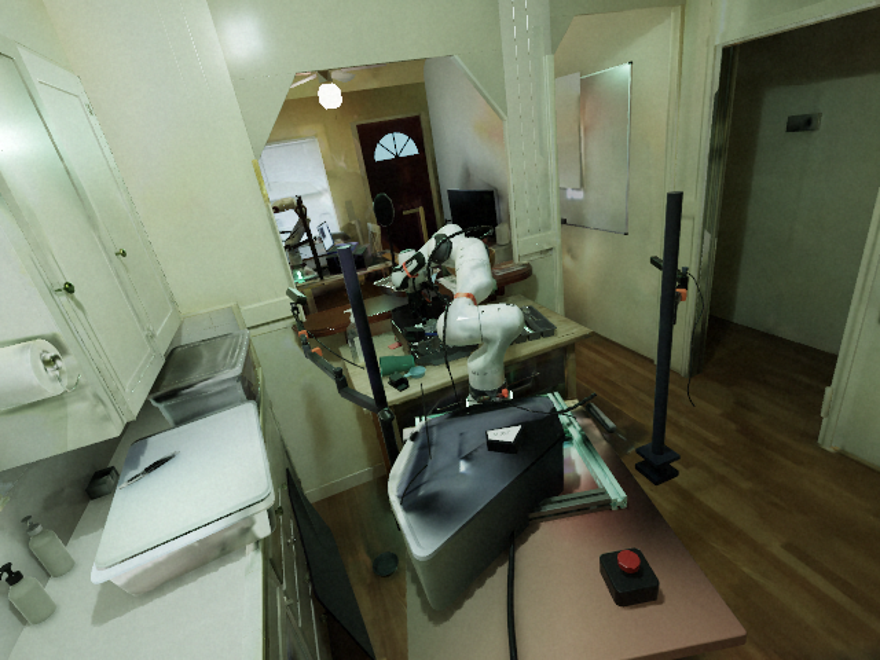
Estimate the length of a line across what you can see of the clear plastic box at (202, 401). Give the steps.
Actual size ≈ 39.4 cm
Endpoints: (169, 421), (256, 369)
Size in the image = √((256 - 169)² + (421 - 369)²) = 101 px
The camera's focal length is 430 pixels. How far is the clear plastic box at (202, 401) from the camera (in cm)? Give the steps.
Depth = focal length · actual size / size in the image = 430 · 39.4 / 101 = 167.7 cm
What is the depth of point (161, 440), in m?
1.391
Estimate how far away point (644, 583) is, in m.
0.839
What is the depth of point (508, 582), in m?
0.919
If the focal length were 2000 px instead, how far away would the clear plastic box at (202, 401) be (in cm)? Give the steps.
Depth = focal length · actual size / size in the image = 2000 · 39.4 / 101 = 780.2 cm
